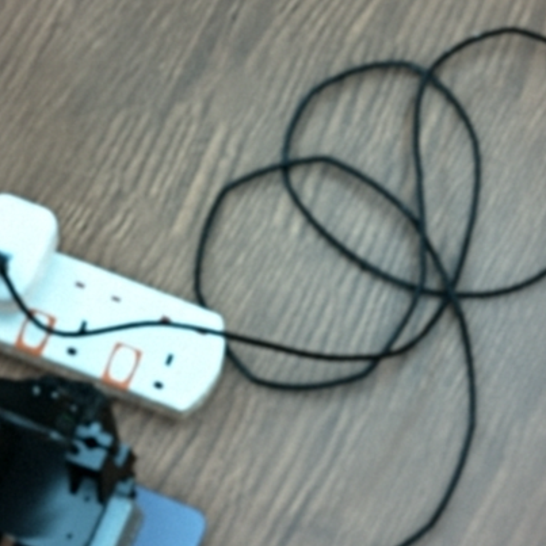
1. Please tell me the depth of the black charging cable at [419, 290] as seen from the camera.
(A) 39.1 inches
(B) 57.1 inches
(A)
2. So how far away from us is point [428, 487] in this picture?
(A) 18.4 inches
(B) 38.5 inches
(B)
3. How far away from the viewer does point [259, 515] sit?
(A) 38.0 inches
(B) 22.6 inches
(A)
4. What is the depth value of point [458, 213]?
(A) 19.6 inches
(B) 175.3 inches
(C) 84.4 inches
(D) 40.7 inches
(D)
